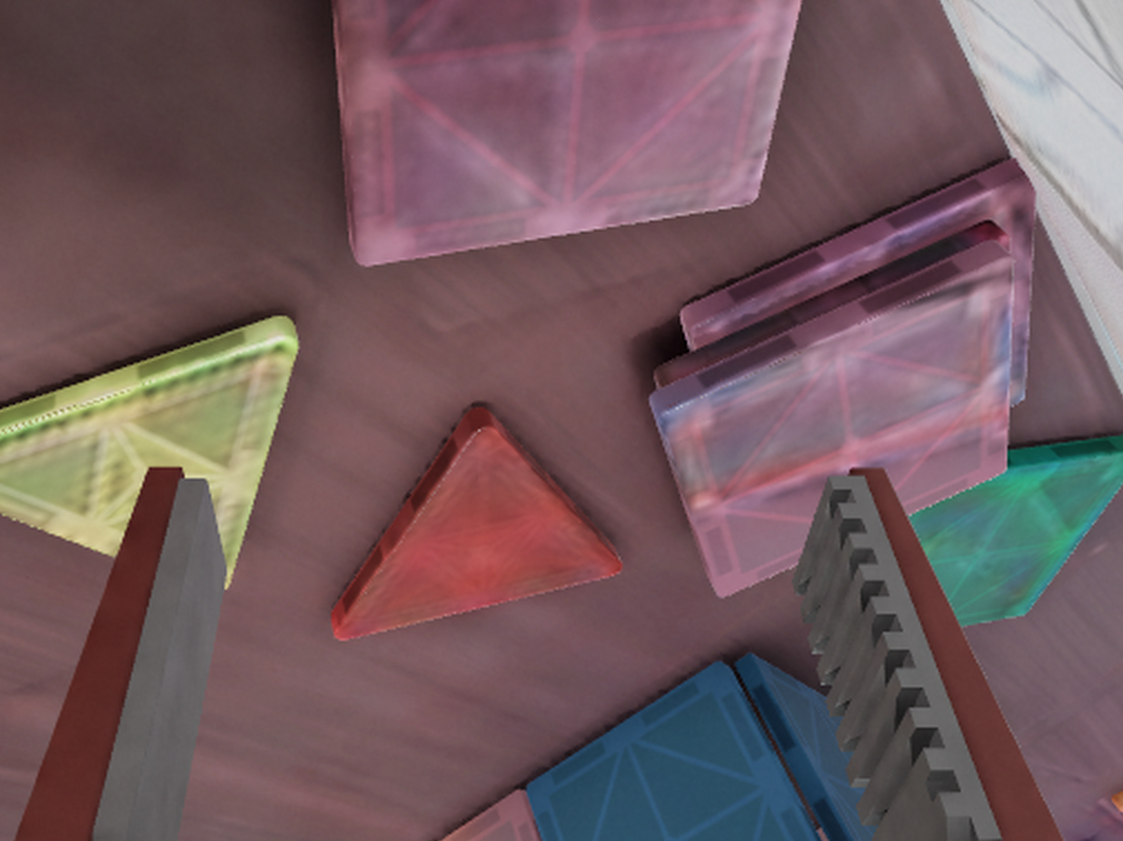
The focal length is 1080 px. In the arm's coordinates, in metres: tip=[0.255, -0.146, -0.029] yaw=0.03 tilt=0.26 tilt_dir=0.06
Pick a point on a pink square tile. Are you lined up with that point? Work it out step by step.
Pink square tile: at (488, 63)
Going straight down, the gripper lands at: (391, 214)
Gap right in the image ≈ 0.016 m
Gap up in the image ≈ 0.026 m
Image right, in the arm's axes = (cos(yaw), sin(yaw)) = (cos(0.03), sin(0.03)) = (1.000, 0.030)
Image up, in the arm's axes = (-sin(yaw), cos(yaw)) = (-0.030, 1.000)
Move = gap right * image right + gap up * image up = 0.016 * (1.000, 0.030) + 0.026 * (-0.030, 1.000) = (0.015, 0.026) m
Target = tip + move = (0.255, -0.146) + (0.015, 0.026) = (0.270, -0.120) m
Length of the move = sqrt(0.015^2 + 0.026^2) = 0.030 m
Lined up (within 0.02 m)? 0.030 >= 0.02, so no
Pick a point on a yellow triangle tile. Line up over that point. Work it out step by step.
Yellow triangle tile: at (101, 437)
Going straight down, the gripper lands at: (391, 214)
Gap right in the image ≈ -0.054 m
Gap up in the image ≈ -0.038 m
Image right, in the arm's axes = (cos(yaw), sin(yaw)) = (cos(0.03), sin(0.03)) = (1.000, 0.030)
Image up, in the arm's axes = (-sin(yaw), cos(yaw)) = (-0.030, 1.000)
Move = gap right * image right + gap up * image up = -0.054 * (1.000, 0.030) + (-0.038) * (-0.030, 1.000) = (-0.053, -0.040) m
Target = tip + move = (0.255, -0.146) + (-0.053, -0.040) = (0.202, -0.186) m
Length of the move = sqrt((-0.053)^2 + (-0.040)^2) = 0.066 m
Lined up before the move (within 0.02 m)? 0.066 >= 0.02, so no
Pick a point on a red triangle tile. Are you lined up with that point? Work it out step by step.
Red triangle tile: at (468, 515)
Going straight down, the gripper lands at: (391, 214)
Gap right in the image ≈ 0.015 m
Gap up in the image ≈ -0.081 m
Image right, in the arm's axes = (cos(yaw), sin(yaw)) = (cos(0.03), sin(0.03)) = (1.000, 0.030)
Image up, in the arm's axes = (-sin(yaw), cos(yaw)) = (-0.030, 1.000)
Move = gap right * image right + gap up * image up = 0.015 * (1.000, 0.030) + (-0.081) * (-0.030, 1.000) = (0.017, -0.081) m
Target = tip + move = (0.255, -0.146) + (0.017, -0.081) = (0.272, -0.227) m
Length of the move = sqrt(0.017^2 + (-0.081)^2) = 0.083 m
Lined up (within 0.02 m)? 0.083 >= 0.02, so no
